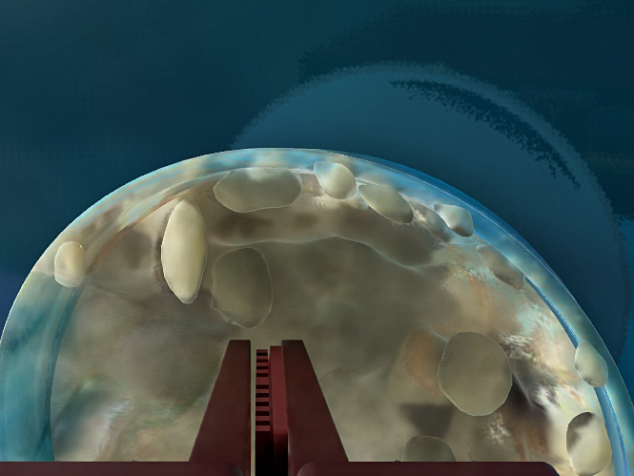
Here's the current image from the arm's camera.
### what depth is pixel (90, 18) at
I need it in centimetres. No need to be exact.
Roughly 21 centimetres.

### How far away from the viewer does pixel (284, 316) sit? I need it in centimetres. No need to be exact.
Close to 19 centimetres.

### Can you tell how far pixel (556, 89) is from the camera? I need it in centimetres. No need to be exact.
I'd say 19 centimetres.

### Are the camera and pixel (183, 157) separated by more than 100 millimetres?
Yes

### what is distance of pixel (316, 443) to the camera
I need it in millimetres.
Approximately 125 millimetres.

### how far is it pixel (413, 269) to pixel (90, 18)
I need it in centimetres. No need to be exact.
9 centimetres

